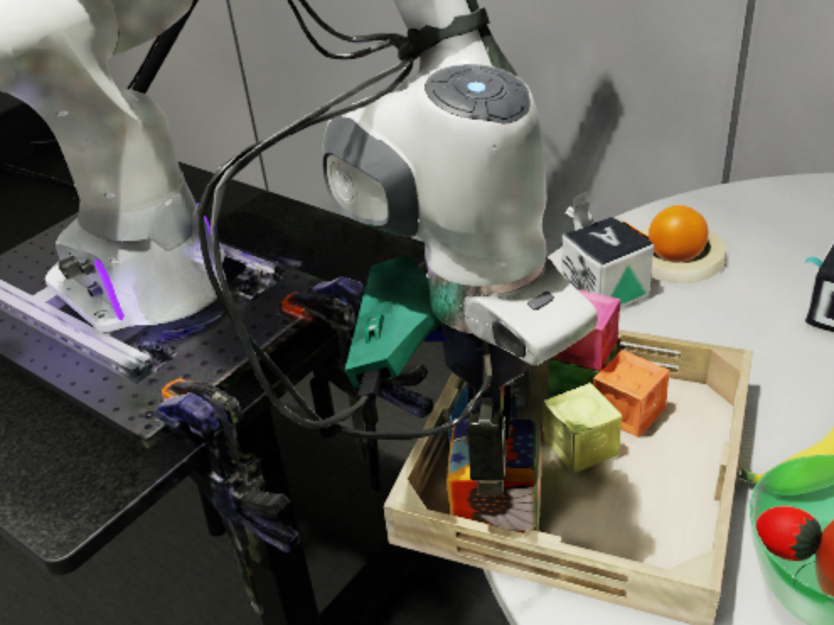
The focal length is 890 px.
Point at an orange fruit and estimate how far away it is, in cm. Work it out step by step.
Position in the image: (683, 223)
Edge pixels: (658, 254), (699, 213)
Span in the image = √((699 - 658)² + (254 - 213)²) = 58 px
True span ≈ 6.8 cm
Distance = focal length × true span / span in the image = 890 × 6.8 / 58 = 104.3 cm
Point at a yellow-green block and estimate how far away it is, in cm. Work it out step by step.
Position in the image: (580, 433)
Edge pixels: (568, 391), (597, 463)
Span in the image = √((597 - 568)² + (463 - 391)²) = 78 px
True span ≈ 7.3 cm
Distance = focal length × true span / span in the image = 890 × 7.3 / 78 = 83.3 cm
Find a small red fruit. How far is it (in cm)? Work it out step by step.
Position in the image: (792, 531)
Edge pixels: (776, 555), (800, 508)
Span in the image = √((800 - 776)² + (555 - 508)²) = 53 px
True span ≈ 4.1 cm
Distance = focal length × true span / span in the image = 890 × 4.1 / 53 = 68.8 cm
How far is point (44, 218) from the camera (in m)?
1.289
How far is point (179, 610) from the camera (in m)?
1.647
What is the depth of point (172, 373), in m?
0.960
